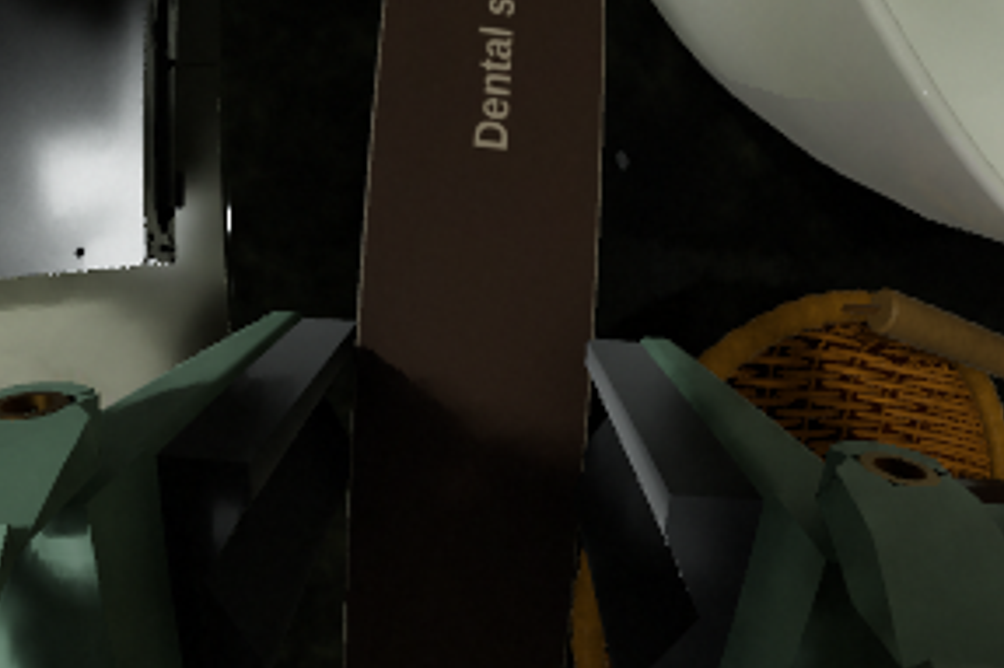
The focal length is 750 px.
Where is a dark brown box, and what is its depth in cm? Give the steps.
Pixel: (456, 403)
Endpoints: (357, 325), (587, 339)
Size in pixels = √((587 - 357)² + (339 - 325)²) = 230 px
Real size ≈ 3.0 cm
Distance from the camera = focal length × real size / size in pixels = 750 × 3.0 / 230 = 9.8 cm
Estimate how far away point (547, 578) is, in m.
0.10
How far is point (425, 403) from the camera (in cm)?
9.5
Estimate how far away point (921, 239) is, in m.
0.27
